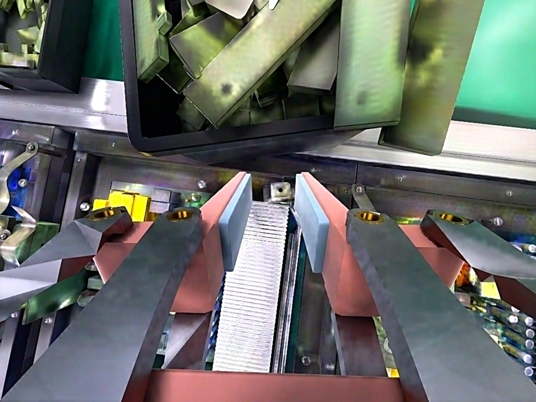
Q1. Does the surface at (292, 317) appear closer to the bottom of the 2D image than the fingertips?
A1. yes

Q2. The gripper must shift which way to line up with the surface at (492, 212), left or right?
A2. right

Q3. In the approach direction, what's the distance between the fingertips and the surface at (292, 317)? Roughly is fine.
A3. 1 inch

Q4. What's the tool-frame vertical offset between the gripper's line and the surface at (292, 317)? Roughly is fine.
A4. down: 6 inches

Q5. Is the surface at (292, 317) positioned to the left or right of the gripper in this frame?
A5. right

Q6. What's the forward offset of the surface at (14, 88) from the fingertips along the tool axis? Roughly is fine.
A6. 4 inches

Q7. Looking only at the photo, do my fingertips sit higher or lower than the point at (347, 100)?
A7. lower

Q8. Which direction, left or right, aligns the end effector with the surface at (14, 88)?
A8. left

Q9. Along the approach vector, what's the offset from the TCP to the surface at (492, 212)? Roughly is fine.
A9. 3 inches

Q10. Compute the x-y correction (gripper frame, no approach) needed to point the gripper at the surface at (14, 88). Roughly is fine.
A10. left: 11 inches and up: 3 inches

